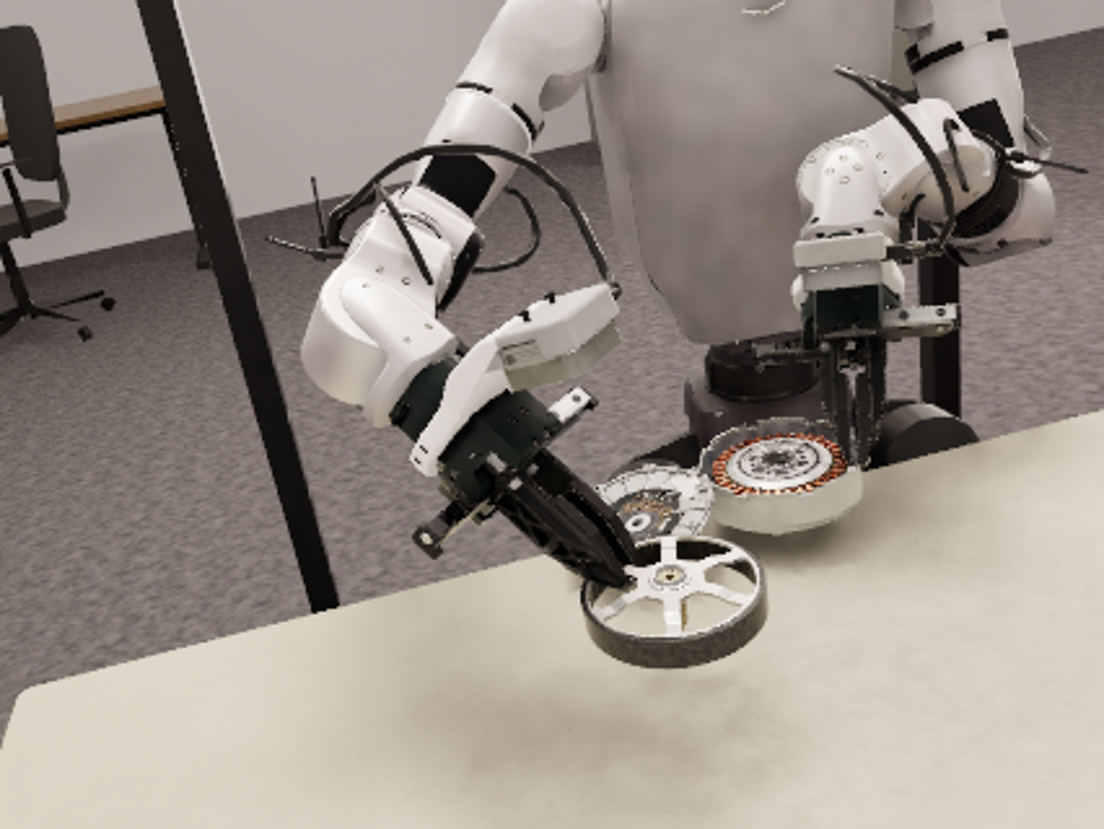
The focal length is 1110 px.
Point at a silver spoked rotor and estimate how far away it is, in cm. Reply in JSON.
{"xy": [656, 579], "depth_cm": 51.3}
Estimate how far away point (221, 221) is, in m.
1.337
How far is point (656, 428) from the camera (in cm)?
262.8
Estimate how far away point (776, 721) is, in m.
0.518
